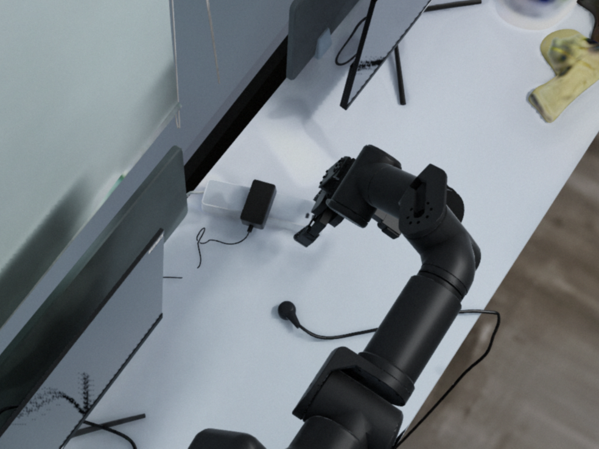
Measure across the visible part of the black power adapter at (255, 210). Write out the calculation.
Physical span ≈ 10.2 cm
Endpoints: (248, 231), (266, 182)
Span in the image = sqrt((266 - 248)^2 + (231 - 182)^2) = 52 px
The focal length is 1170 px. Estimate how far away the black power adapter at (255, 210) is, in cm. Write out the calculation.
Distance from the camera = focal length * physical span / span in the image = 1170 * 10.2 / 52 = 229.5 cm
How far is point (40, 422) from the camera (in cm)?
178.2
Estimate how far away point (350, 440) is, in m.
1.559
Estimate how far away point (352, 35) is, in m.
2.511
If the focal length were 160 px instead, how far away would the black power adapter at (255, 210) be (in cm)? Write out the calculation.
Distance from the camera = focal length * physical span / span in the image = 160 * 10.2 / 52 = 31.4 cm
